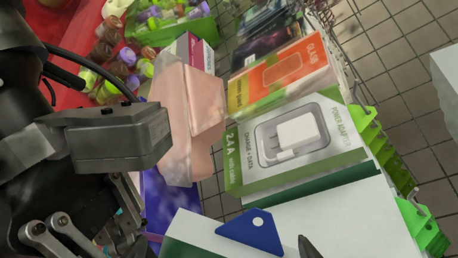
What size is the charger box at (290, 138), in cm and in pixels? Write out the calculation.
Actual size ≈ 18.4 cm
Endpoints: (223, 160), (377, 112)
Size in pixels = √((377 − 223)² + (160 − 112)²) = 161 px
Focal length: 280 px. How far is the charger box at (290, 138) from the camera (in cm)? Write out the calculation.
Depth = focal length × actual size ÷ size in pixels = 280 × 18.4 ÷ 161 = 32.0 cm
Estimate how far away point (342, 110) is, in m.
0.307
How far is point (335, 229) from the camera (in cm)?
30.1
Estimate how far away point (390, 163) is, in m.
0.377
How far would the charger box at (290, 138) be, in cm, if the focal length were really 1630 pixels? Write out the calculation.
Depth = focal length × actual size ÷ size in pixels = 1630 × 18.4 ÷ 161 = 186.3 cm
